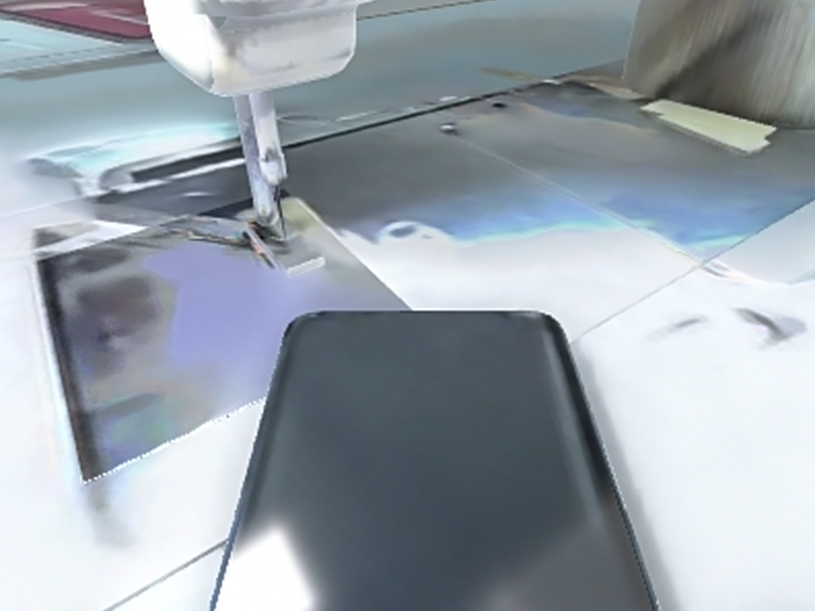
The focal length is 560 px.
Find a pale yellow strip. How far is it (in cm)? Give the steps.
Pixel: (731, 134)
Edge pixels: (638, 109), (769, 143)
Size in pixels = √((769 - 638)² + (143 - 109)²) = 135 px
Actual size ≈ 6.6 cm
Distance from the camera = focal length · actual size / size in pixels = 560 · 6.6 / 135 = 27.4 cm
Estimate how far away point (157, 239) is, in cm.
20.5
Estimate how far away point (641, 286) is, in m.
0.179
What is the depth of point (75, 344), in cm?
15.9
